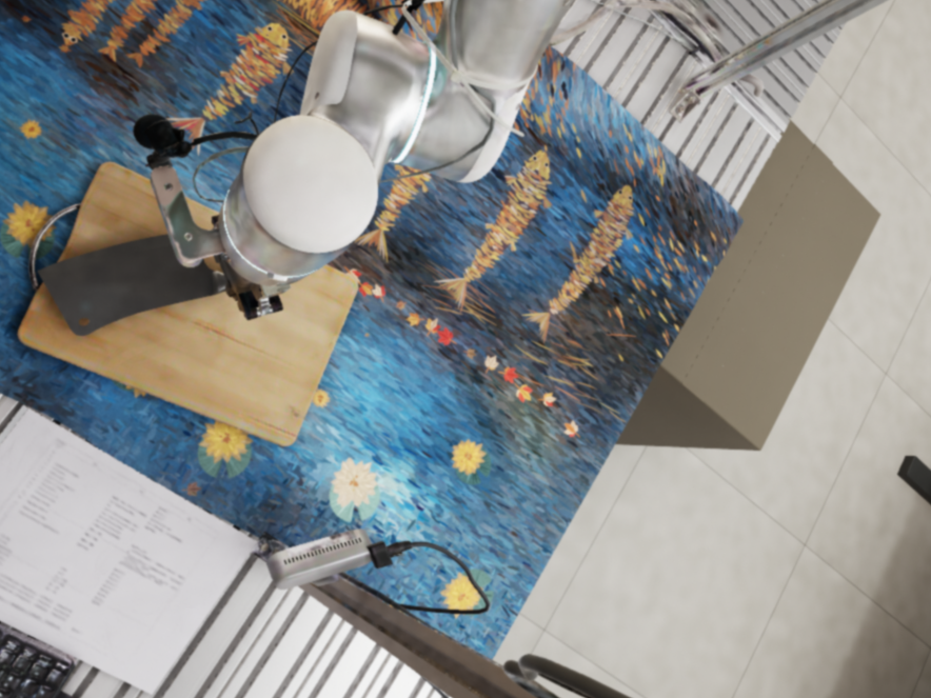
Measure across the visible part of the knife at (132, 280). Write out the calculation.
Physical size ≈ 8.1 cm
Edges: (121, 243), (142, 311)
Size in the image = √((142 − 121)² + (311 − 243)²) = 71 px
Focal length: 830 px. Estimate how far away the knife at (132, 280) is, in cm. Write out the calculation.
Distance from the camera = focal length × physical size / size in the image = 830 × 8.1 / 71 = 94.7 cm
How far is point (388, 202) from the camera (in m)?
1.129
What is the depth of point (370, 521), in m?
1.093
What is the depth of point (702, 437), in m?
1.752
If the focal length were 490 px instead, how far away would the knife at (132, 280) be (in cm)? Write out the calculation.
Distance from the camera = focal length × physical size / size in the image = 490 × 8.1 / 71 = 55.9 cm
